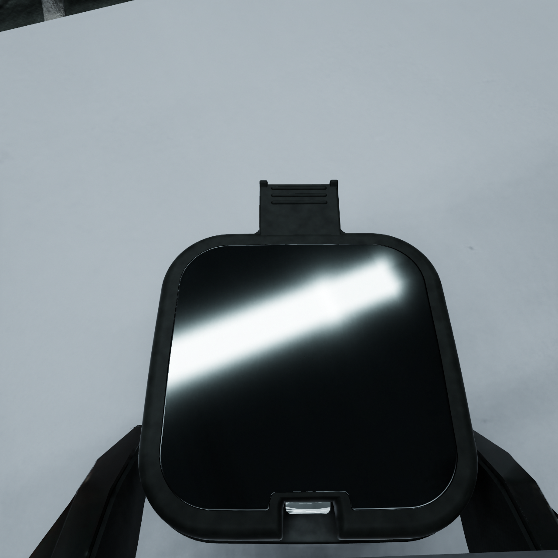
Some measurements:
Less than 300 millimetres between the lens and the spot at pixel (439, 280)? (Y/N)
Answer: Y
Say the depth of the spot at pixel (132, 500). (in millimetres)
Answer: 108
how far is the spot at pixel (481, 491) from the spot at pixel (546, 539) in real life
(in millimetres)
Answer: 19
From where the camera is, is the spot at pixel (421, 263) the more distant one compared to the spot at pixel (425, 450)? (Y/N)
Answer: Y
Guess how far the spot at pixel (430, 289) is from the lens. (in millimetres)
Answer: 115
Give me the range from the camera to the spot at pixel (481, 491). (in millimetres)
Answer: 105
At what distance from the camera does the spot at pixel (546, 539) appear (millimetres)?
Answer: 86
